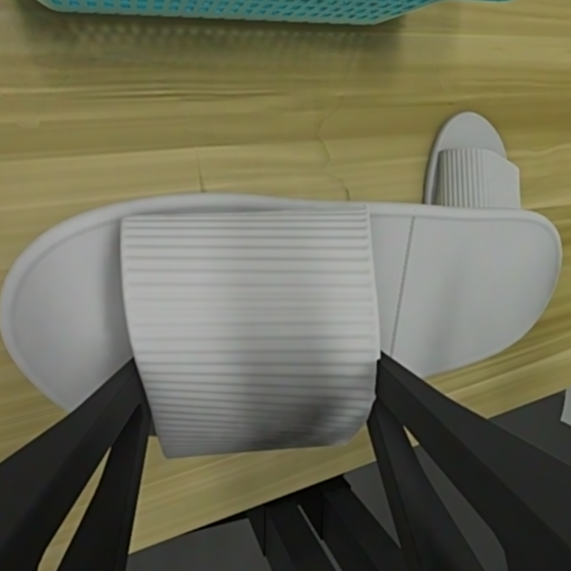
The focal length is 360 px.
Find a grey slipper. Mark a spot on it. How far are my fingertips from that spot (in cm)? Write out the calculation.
Where the fingertips would meet: pixel (255, 364), depth: about 11.2 cm
Grey slipper: pixel (215, 322), depth: about 9.1 cm
Ahead = object depth - fingertip depth = 9.1 - 11.2 = -2.1 cm
Right of the fingertips: about -1.1 cm
Down from the fingertips: about -1.5 cm
Straight-line distance = sqrt(ahead^2 + right^2 + down^2) = sqrt((-2.1)^2 + (-1.1)^2 + (-1.5)^2) = 2.8 cm
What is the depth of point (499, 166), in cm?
31.7
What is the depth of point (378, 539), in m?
0.463
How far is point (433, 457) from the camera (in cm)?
7.1
